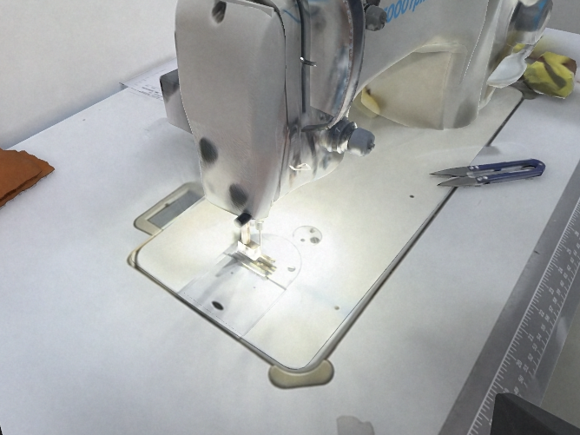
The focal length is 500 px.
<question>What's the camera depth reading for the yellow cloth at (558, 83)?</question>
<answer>23.6 inches</answer>
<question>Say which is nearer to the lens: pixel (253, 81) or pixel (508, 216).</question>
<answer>Pixel (253, 81)</answer>
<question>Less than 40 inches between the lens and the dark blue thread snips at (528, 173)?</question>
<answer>Yes</answer>
